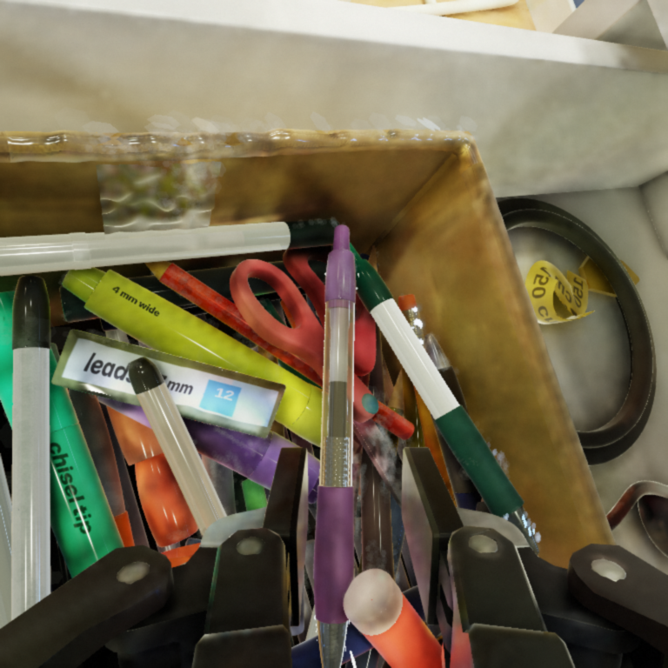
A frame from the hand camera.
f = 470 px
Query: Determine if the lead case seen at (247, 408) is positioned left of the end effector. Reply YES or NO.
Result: YES
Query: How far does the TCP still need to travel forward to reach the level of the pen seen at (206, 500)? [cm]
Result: 0.5 centimeters
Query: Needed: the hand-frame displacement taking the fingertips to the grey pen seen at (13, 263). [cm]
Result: left 9.0 centimeters, up 5.8 centimeters, forward 0.8 centimeters
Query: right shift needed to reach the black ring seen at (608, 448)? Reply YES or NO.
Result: YES
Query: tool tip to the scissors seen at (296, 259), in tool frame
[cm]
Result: left 2.0 centimeters, up 5.6 centimeters, forward 5.9 centimeters
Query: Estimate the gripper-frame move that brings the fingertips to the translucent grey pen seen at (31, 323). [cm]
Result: left 8.8 centimeters, up 4.2 centimeters, forward 0.9 centimeters
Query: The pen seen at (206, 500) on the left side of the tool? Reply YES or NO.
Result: YES
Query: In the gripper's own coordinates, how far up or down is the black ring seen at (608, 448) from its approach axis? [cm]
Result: down 6.2 centimeters
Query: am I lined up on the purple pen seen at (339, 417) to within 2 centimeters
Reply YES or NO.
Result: YES
